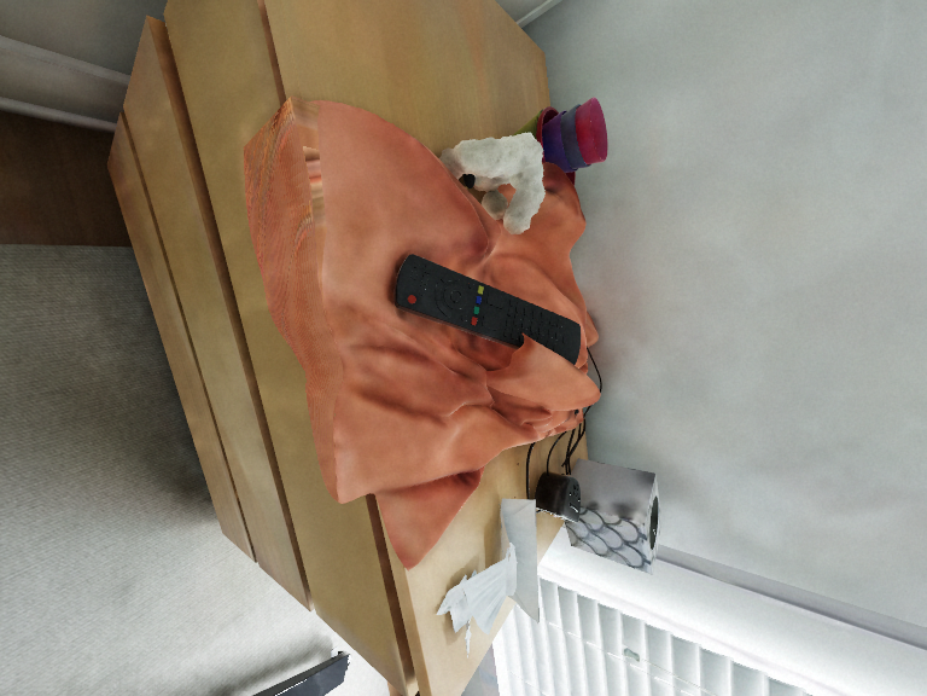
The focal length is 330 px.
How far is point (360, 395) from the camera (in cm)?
26.3
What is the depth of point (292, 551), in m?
0.496
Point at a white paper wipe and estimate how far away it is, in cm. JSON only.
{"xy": [519, 575], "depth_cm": 41.7}
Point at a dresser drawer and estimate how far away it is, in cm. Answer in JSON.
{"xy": [243, 425], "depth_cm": 50.4}
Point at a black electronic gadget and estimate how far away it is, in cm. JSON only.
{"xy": [554, 500], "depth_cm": 47.9}
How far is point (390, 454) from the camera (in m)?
0.272
